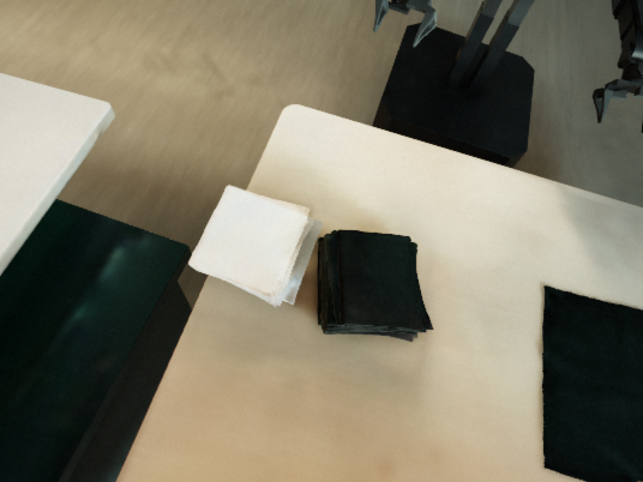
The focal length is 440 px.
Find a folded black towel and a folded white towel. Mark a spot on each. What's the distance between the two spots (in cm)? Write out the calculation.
Folded black towel: pixel (332, 278), depth ≈ 70.2 cm
Folded white towel: pixel (244, 232), depth ≈ 72.1 cm
Gap across the image ≈ 16.2 cm
Depth gap = 72.1 - 70.2 = 1.9 cm
Total distance = √(gap across the image² + depth gap²) = √(16.2² + 1.9²) = 16.3 cm
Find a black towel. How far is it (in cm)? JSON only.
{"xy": [626, 404], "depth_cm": 78.0}
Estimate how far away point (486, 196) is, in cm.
96.2
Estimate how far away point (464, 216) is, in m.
0.926
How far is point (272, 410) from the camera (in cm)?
68.4
